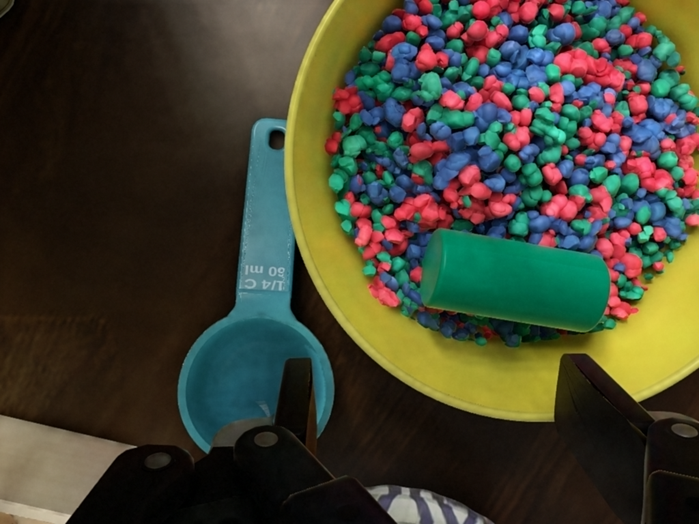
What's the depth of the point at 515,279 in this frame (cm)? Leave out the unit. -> 20.7
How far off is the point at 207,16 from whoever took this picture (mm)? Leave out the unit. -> 260
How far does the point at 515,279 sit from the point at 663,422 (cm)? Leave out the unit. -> 9.3
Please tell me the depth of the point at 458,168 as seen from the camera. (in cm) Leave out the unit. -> 21.6
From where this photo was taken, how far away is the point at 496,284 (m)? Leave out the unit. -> 0.207
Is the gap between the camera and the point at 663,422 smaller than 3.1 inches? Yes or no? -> No.
